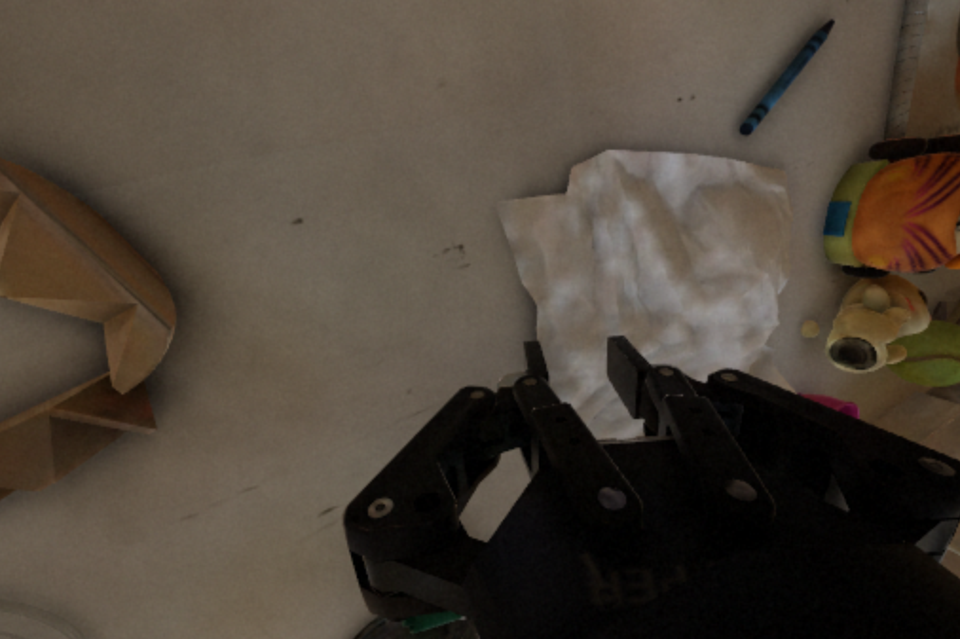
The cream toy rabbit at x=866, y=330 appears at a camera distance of 25.7cm.
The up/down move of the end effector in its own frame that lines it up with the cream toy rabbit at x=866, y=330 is 1.9cm down.
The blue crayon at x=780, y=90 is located 19.9cm from the end effector's fingertips.
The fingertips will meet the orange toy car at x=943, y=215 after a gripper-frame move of 24.8cm to the right, 6.1cm up and 7.1cm forward.
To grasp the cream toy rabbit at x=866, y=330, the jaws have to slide right.
